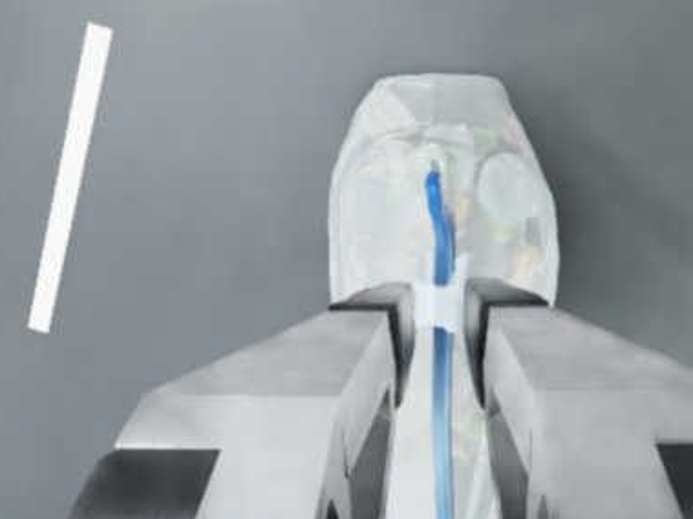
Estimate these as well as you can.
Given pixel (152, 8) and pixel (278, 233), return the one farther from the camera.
pixel (278, 233)

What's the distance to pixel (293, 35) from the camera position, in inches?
11

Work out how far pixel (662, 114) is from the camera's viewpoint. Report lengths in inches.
11

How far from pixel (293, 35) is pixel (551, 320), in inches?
8

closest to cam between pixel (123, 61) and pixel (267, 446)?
pixel (267, 446)

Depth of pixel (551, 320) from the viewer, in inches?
5

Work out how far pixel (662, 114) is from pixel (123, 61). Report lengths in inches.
8

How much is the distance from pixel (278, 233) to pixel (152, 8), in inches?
4

